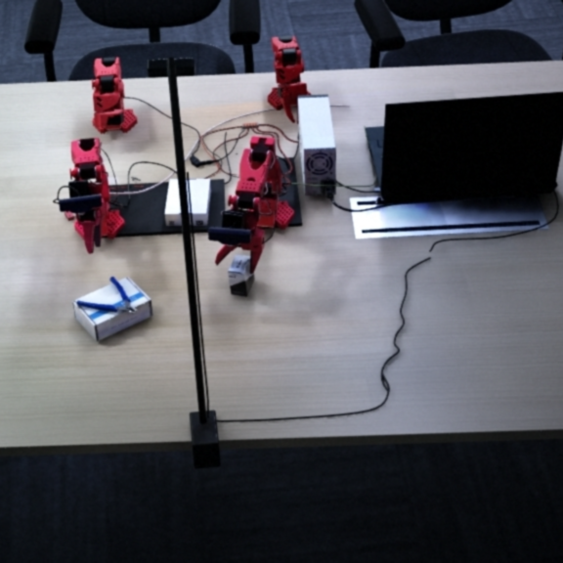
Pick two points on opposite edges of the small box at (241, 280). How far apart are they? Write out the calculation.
Real size ≈ 8.5 cm
Endpoints: (241, 255), (241, 296)
Size in the image = 296 − 255 = 41 px
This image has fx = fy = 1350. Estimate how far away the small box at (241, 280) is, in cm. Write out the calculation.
Distance from the camera = focal length × real size ÷ size in the image = 1350 × 8.5 ÷ 41 = 279.9 cm
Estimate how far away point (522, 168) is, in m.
3.001
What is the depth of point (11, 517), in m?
3.366
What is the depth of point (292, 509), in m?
3.337
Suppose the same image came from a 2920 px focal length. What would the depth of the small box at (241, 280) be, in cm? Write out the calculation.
Distance from the camera = focal length × real size ÷ size in the image = 2920 × 8.5 ÷ 41 = 605.4 cm
